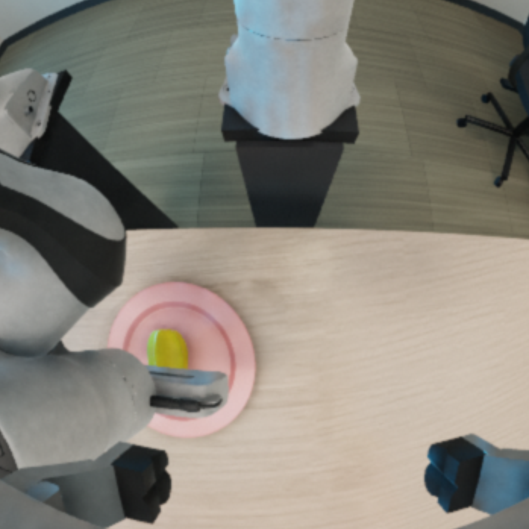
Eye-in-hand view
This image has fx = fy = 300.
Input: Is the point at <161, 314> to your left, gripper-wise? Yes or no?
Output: yes
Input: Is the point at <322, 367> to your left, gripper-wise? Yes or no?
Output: no
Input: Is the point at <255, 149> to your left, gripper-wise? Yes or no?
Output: yes
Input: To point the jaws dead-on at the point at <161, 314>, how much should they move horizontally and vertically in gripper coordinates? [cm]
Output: left 19.1cm / up 3.9cm
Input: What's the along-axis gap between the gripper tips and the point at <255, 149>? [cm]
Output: 25.9cm
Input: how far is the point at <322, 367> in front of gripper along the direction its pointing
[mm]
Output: 366mm
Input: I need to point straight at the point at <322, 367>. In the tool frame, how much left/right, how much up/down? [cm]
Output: right 5.7cm / down 3.9cm
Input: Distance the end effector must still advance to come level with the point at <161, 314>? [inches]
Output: 14.2in
